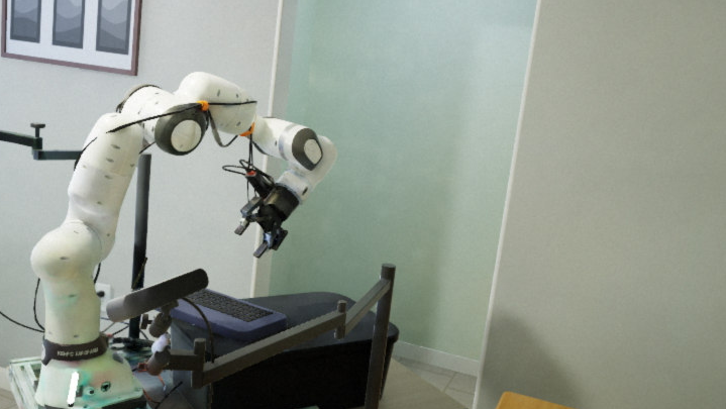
How far is the surface at (9, 407) from where the picture was taken? I need it in metres. A rough figure will do. Just the number.
Answer: 3.1
How far into the scene is the surface at (84, 408), counting from the camera? I need it in metres. A rough figure will do. Just the number.
Answer: 1.6
Find the depth of the surface at (499, 267). I need it in metres. A rough figure will do. Just the number.
Answer: 2.4
Which of the surface at (199, 303) or the surface at (77, 406) is the shorter distance from the camera?
Answer: surface at (77, 406)
From where this photo was taken, how far away is the surface at (122, 390)? I need it in metres. A rough figure will do. Just the number.
Answer: 1.6
What's the z-distance of the surface at (63, 58) from the camera? I need it in metres. A rough figure will do. Just the number.
Answer: 2.9
